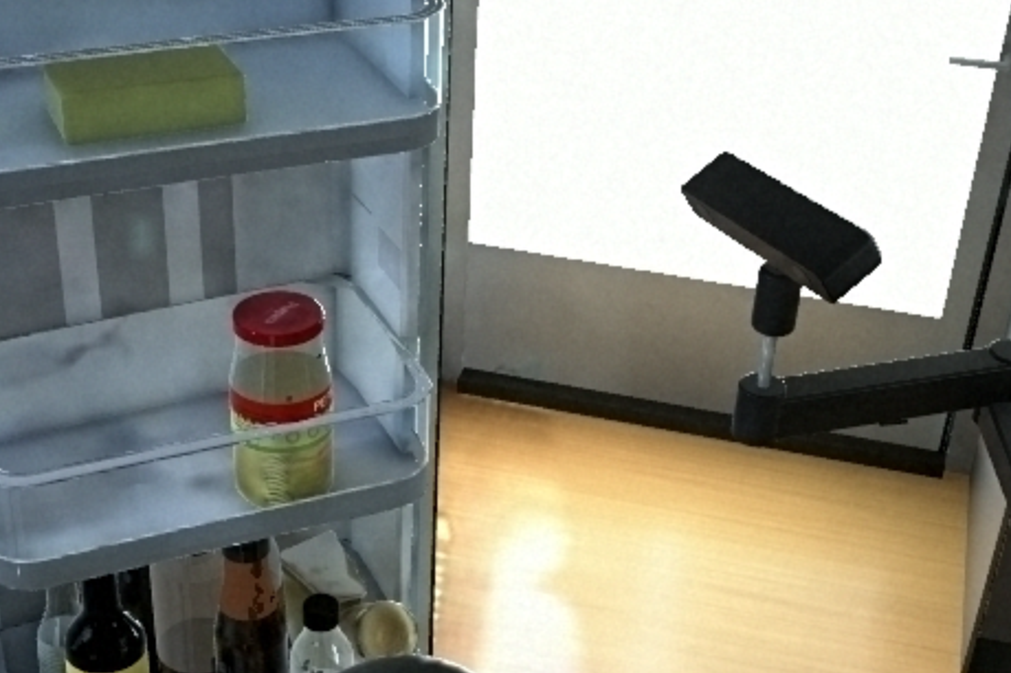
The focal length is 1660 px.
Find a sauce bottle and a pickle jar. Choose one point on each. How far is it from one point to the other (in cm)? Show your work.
Sauce bottle: pixel (256, 643), depth ≈ 131.4 cm
Pickle jar: pixel (275, 377), depth ≈ 118.6 cm
Difference across the image ≈ 20.7 cm
Depth difference = 131.4 − 118.6 = 12.8 cm
Total distance = √(difference across the image² + depth difference²) = √(20.7² + 12.8²) = 24.3 cm
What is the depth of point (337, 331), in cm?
141.5
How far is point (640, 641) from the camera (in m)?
2.99
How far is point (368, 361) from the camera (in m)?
1.37
